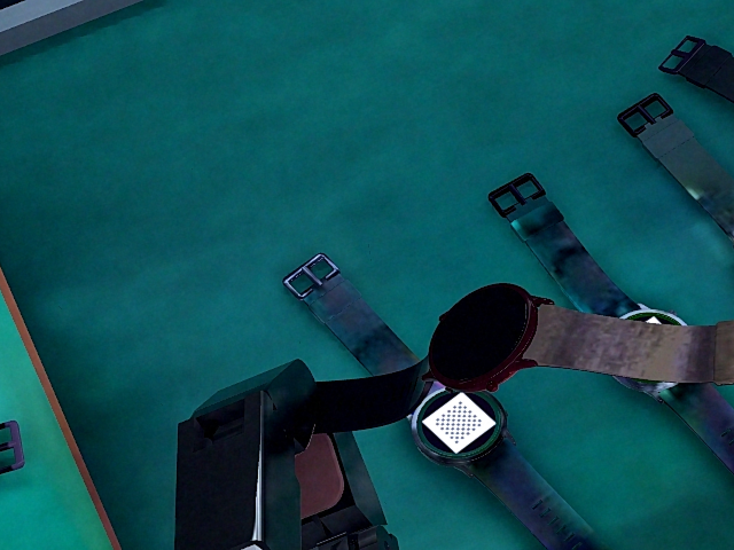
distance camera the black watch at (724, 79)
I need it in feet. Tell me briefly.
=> The camera is separated from the black watch at (724, 79) by 5.3 feet.
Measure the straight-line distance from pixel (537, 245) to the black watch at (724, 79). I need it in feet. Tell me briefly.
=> A string stretched from pixel (537, 245) to the black watch at (724, 79) would measure 0.4 feet.
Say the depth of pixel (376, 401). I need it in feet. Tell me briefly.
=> Looking through the camera, pixel (376, 401) is about 4.0 feet away.
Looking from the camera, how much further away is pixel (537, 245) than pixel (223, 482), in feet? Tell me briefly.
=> Seen from the camera, pixel (537, 245) lies further off than pixel (223, 482) by about 1.4 feet.
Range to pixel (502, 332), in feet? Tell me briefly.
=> From the lens, pixel (502, 332) is about 3.8 feet away.
